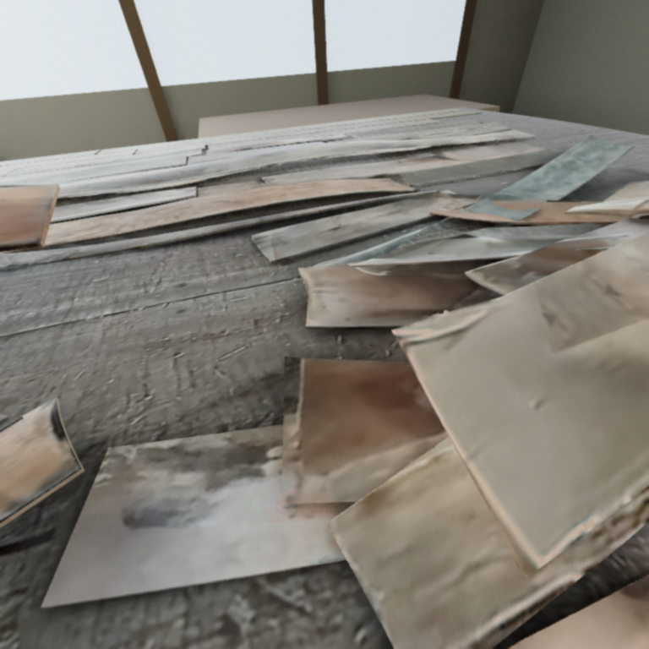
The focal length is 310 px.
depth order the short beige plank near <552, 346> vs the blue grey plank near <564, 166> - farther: blue grey plank
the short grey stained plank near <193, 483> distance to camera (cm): 17.7
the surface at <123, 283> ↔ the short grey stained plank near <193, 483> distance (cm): 26.1
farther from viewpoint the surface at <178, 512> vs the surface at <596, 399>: surface at <178, 512>
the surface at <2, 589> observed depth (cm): 14.9
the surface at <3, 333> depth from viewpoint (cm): 29.3
